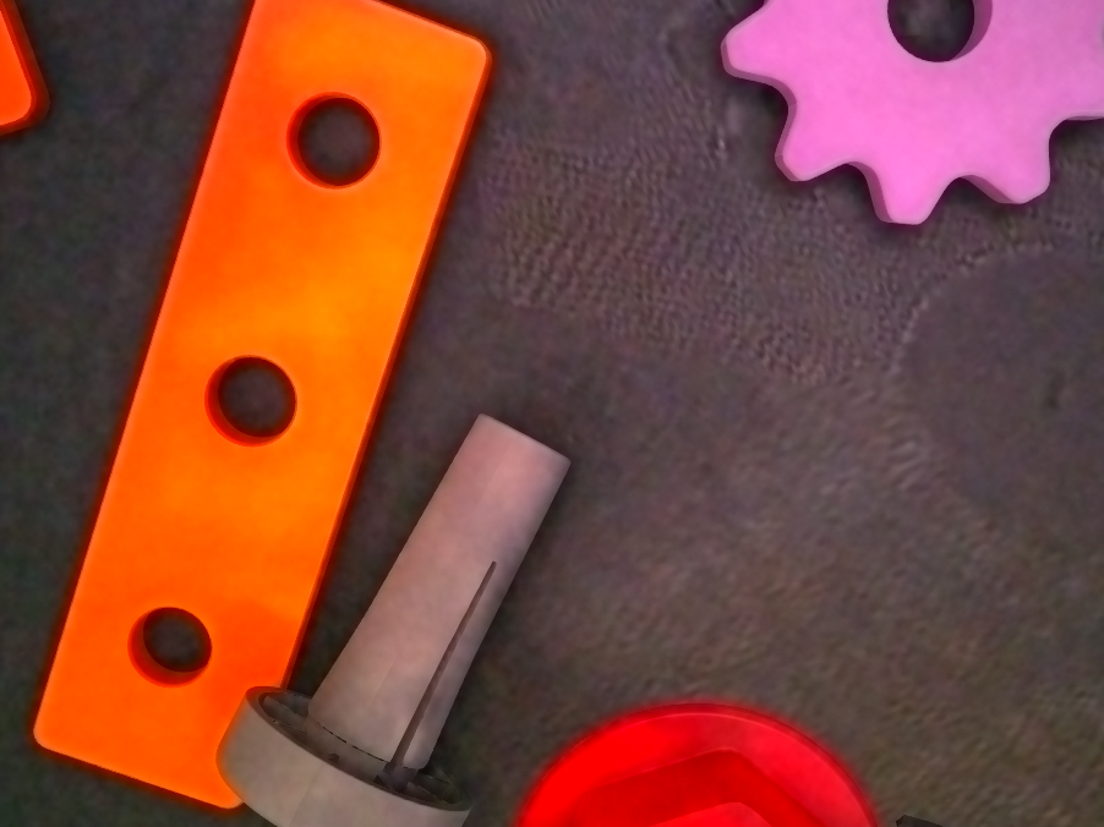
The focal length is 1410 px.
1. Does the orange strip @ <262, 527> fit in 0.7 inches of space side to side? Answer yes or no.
No
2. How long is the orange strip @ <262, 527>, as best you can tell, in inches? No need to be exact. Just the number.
4
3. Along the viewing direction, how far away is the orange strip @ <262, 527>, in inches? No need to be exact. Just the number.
7
